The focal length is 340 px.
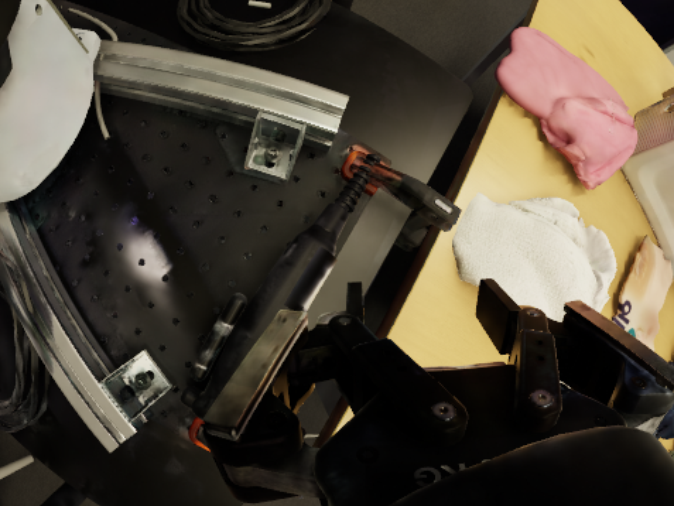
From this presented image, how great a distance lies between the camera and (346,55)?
32.2cm

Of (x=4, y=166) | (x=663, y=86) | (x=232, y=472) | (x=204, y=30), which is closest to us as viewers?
(x=232, y=472)

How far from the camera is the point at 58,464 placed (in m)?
0.218

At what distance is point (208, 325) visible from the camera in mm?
257

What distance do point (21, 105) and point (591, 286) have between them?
52.2cm

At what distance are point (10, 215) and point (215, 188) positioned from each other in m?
0.193

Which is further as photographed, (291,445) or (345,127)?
(345,127)

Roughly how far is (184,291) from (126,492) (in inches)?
8.54

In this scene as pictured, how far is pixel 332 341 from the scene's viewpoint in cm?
11.7

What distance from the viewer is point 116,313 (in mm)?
249

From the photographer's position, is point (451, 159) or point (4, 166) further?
point (451, 159)

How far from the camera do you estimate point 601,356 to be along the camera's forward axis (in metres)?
0.090

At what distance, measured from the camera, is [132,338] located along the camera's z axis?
0.243 m

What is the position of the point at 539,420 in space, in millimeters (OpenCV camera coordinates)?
(46, 38, 63)

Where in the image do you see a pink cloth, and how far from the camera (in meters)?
[564, 99], 0.329 meters

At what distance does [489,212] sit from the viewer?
1.069ft

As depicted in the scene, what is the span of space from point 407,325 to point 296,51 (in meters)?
0.298

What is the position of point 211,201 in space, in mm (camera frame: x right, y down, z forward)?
(-106, -44, 272)
